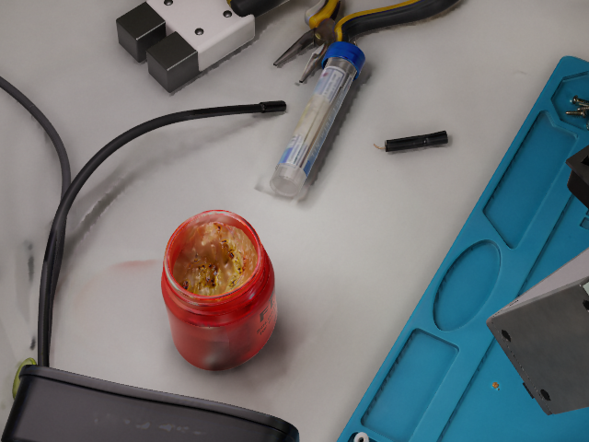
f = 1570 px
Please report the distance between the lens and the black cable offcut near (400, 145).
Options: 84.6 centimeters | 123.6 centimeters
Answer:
84.6 centimeters
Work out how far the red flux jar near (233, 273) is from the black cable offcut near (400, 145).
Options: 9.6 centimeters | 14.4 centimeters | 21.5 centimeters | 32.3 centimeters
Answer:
14.4 centimeters
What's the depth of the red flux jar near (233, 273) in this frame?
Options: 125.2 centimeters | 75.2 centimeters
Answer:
75.2 centimeters
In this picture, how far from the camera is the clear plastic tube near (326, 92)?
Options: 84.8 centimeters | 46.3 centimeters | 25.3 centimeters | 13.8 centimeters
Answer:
84.8 centimeters
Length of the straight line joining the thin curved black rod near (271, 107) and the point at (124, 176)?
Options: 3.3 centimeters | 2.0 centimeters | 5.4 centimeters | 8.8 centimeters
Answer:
8.8 centimeters
